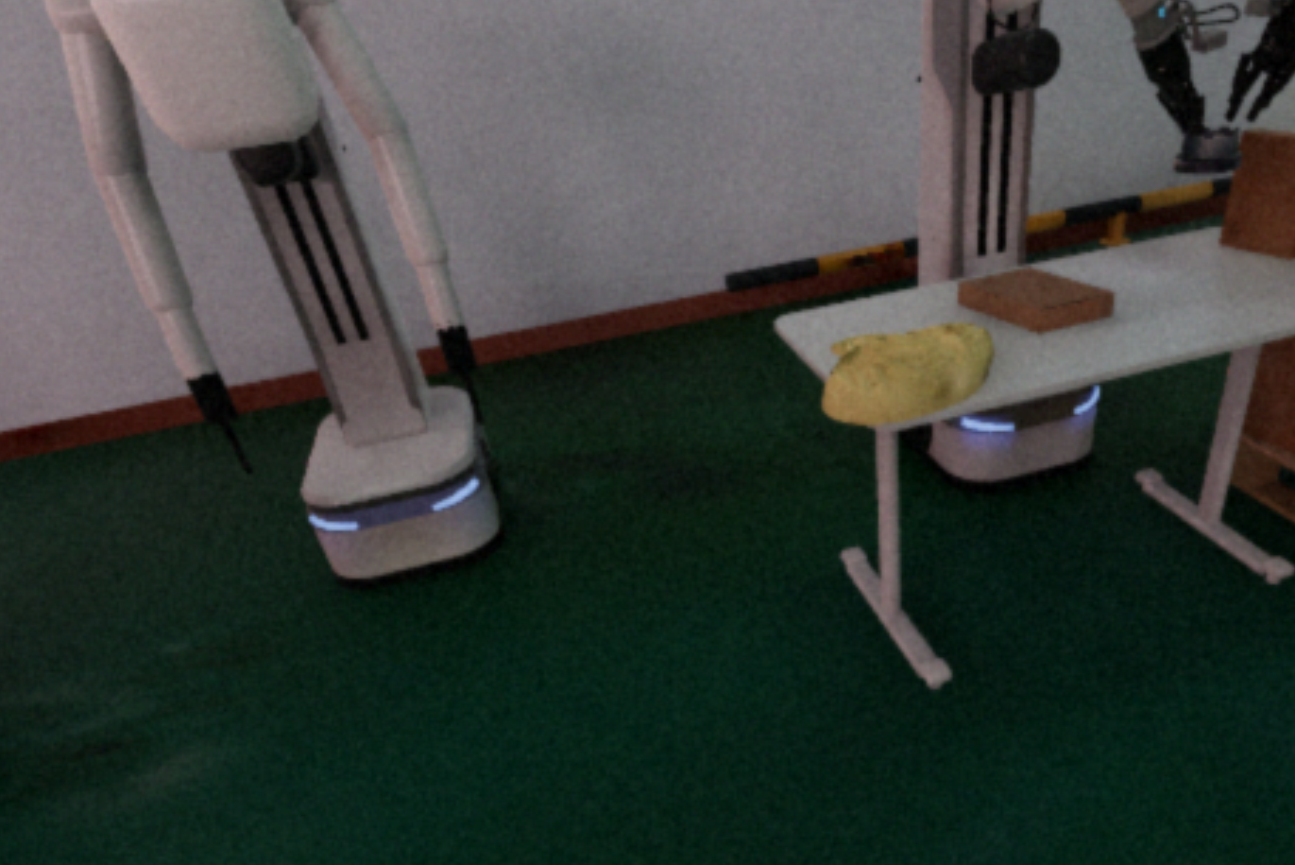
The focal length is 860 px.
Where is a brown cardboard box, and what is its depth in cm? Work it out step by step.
Pixel: (1052, 296)
Edge pixels: (968, 280), (1099, 319)
Size in the image = sqrt((1099 - 968)^2 + (319 - 280)^2) = 137 px
True size: about 28.2 cm
Distance from the camera = focal length * true size / size in the image = 860 * 28.2 / 137 = 177.0 cm
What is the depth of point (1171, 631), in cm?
198.3
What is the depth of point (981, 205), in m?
2.365
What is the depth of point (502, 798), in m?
1.762
